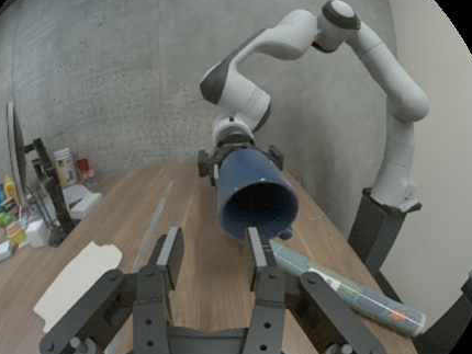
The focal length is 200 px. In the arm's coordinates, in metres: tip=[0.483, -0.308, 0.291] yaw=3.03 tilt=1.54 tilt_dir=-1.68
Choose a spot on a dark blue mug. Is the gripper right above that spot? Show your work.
Dark blue mug: pixel (238, 203)
Where the gripper would land: (222, 345)
Offset right in the image ≈ 0.027 m
Offset up in the image ≈ 0.135 m
Image right, in the arm's axes = (cos(yaw), sin(yaw)) = (cos(3.03), sin(3.03)) = (-0.994, 0.111)
Image up, in the arm's axes = (-sin(yaw), cos(yaw)) = (-0.111, -0.994)
Move = offset right × image right + offset up × image up = 0.027 × (-0.994, 0.111) + 0.135 × (-0.111, -0.994) = (-0.042, -0.131) m
New position = tip + move = (0.483, -0.308) + (-0.042, -0.131) = (0.441, -0.439) m
Distance to move = √((-0.042)² + (-0.131)²) = 0.138 m
Lined up (within 0.02 m)? 0.138 ≥ 0.02, so no
